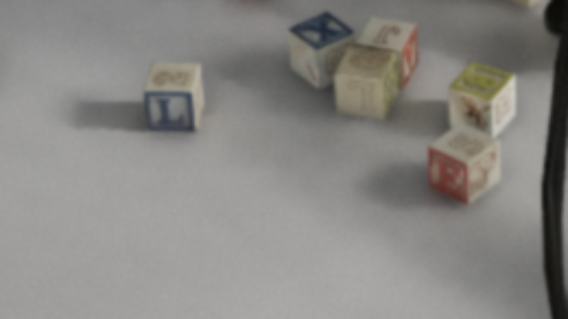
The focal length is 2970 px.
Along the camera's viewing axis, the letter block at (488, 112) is 1.8 metres out.
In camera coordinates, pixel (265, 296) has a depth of 1.7 metres.
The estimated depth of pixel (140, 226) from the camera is 1.7 metres.
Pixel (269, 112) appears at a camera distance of 1.8 metres.
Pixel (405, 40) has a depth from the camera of 1.8 metres.
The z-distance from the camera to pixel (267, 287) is 1.7 metres.
